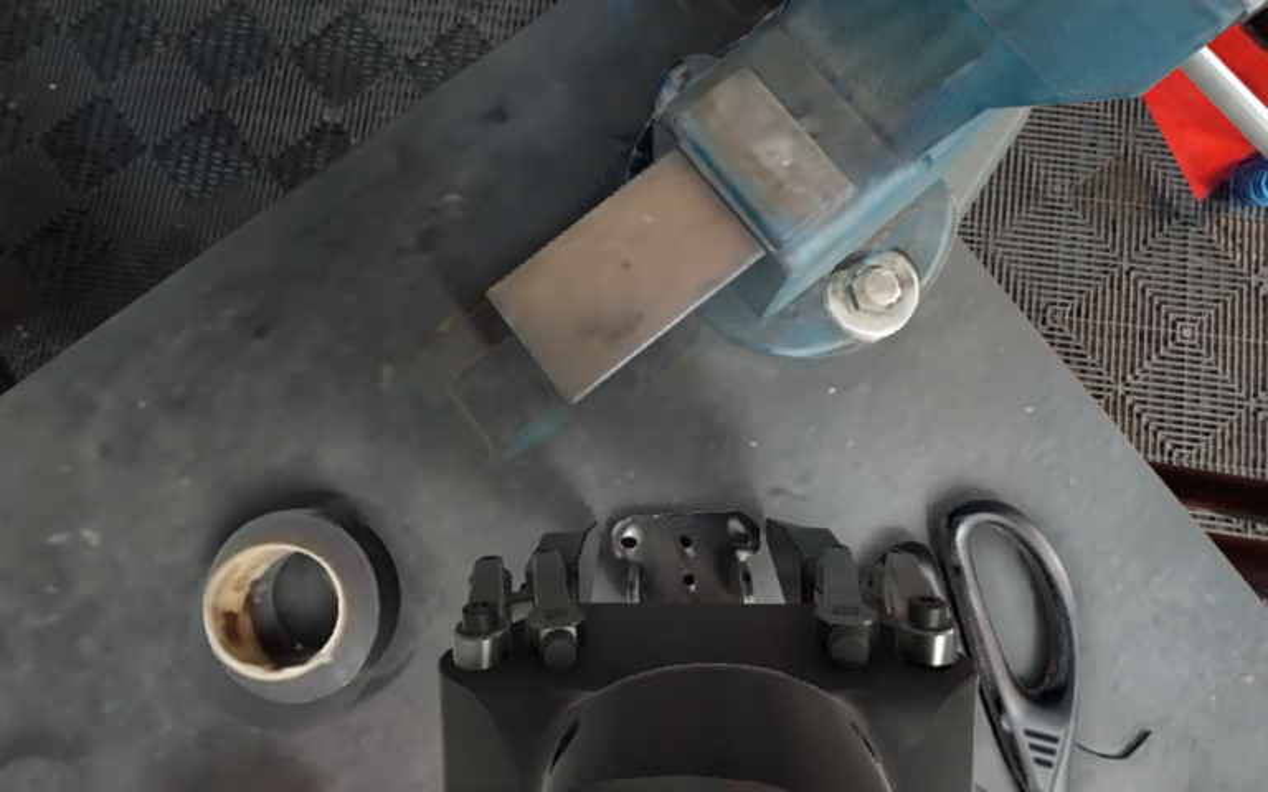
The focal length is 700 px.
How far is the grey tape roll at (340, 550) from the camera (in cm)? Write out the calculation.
True size: about 6.1 cm
Edges: (302, 508), (302, 702)
Size in the image = 702 - 508 = 194 px
Distance = focal length * true size / size in the image = 700 * 6.1 / 194 = 22.0 cm
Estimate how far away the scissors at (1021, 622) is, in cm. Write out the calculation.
True size: about 9.1 cm
Edges: (986, 498), (1069, 786)
Size in the image = sqrt((1069 - 986)^2 + (786 - 498)^2) = 300 px
Distance = focal length * true size / size in the image = 700 * 9.1 / 300 = 21.2 cm
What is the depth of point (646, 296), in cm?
18.8
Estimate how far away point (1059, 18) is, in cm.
14.5
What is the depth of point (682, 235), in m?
0.189
